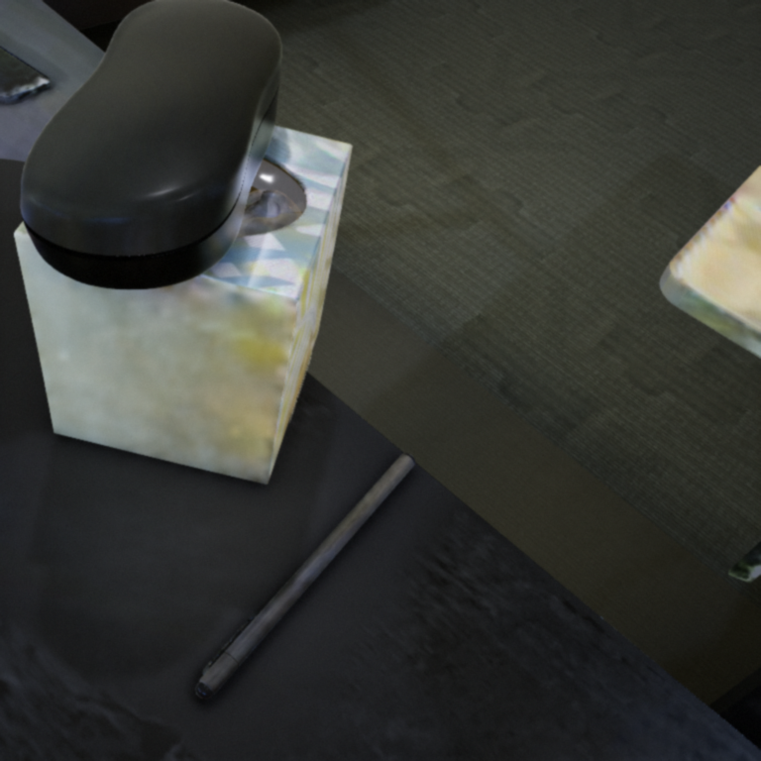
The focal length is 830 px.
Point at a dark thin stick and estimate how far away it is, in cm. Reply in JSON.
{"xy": [229, 659], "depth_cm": 34.5}
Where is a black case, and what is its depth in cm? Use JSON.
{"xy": [119, 205], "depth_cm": 27.4}
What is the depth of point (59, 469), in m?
0.399
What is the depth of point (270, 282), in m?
0.319
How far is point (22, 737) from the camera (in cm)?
32.1
